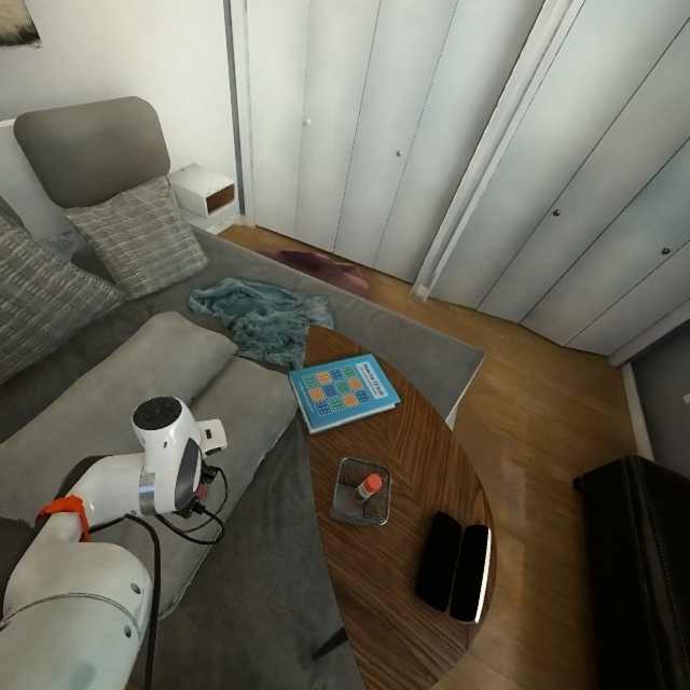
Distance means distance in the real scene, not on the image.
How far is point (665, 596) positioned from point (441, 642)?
126.6 centimetres

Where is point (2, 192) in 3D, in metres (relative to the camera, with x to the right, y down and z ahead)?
(-1.408, -0.628, 1.274)

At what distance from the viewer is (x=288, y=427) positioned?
1.20 m

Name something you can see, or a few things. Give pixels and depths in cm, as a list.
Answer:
- patterned pillow (151,242): 142.1 cm
- wire mesh container (348,508): 61.2 cm
- glasses case (466,594): 53.8 cm
- blue book (349,397): 73.4 cm

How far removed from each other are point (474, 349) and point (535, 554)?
1.06 m

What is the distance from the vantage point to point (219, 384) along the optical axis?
1.07 metres

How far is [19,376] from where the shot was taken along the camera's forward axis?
1119 mm

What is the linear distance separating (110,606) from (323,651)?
0.76 meters

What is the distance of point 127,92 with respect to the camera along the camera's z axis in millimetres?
1567

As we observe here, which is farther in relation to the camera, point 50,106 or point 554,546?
point 554,546

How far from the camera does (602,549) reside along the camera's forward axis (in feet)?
4.79

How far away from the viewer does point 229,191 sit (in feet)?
6.86

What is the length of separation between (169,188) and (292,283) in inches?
29.92

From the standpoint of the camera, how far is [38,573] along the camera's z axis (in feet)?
0.92

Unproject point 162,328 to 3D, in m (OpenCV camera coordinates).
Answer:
(-0.649, -0.059, 1.100)

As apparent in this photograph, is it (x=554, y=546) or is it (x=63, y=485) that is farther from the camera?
(x=554, y=546)

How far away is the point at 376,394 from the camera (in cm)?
76.0

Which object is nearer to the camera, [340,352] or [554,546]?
[340,352]
